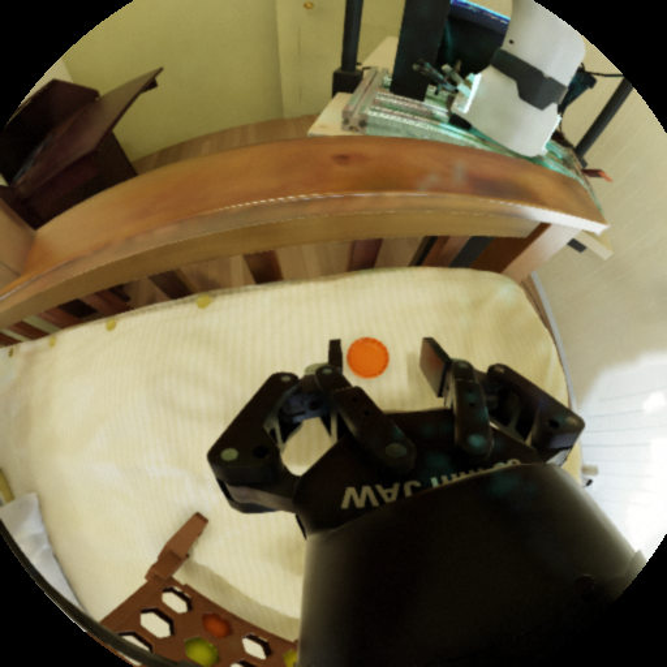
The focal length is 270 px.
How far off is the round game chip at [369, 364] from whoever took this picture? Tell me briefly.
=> Depth: 196 millimeters.
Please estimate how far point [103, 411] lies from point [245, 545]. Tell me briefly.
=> Roughly 174 millimeters.
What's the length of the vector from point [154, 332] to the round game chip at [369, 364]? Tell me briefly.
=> Just about 191 millimeters.
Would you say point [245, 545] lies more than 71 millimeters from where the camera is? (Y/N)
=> Y
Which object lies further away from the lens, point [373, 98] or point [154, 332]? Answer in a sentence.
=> Point [373, 98] is the more distant one.
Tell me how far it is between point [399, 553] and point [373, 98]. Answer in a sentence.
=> My estimate is 498 millimeters.
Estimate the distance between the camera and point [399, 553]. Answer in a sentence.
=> I'd say 29 millimeters.
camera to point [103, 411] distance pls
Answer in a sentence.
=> That's 175 millimeters.
